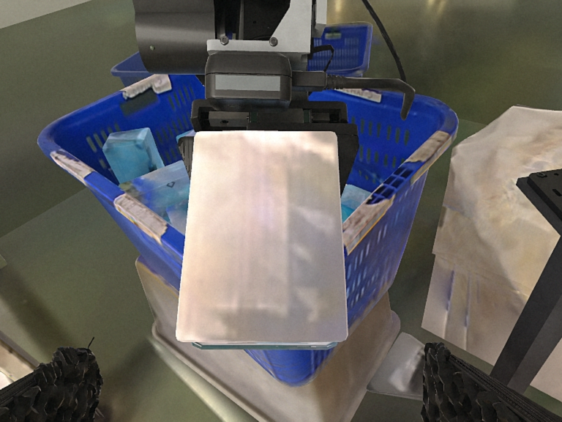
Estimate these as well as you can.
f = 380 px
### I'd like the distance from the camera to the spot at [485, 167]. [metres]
1.117

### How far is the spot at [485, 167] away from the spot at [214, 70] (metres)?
1.136

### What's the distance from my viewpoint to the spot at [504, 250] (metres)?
0.886

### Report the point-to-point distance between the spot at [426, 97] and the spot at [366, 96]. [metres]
0.113

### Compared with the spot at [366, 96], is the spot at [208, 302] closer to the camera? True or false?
true

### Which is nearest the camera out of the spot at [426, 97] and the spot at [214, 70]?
spot at [214, 70]

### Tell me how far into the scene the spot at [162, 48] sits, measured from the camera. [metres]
0.281

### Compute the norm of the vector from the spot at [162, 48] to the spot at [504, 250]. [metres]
0.886

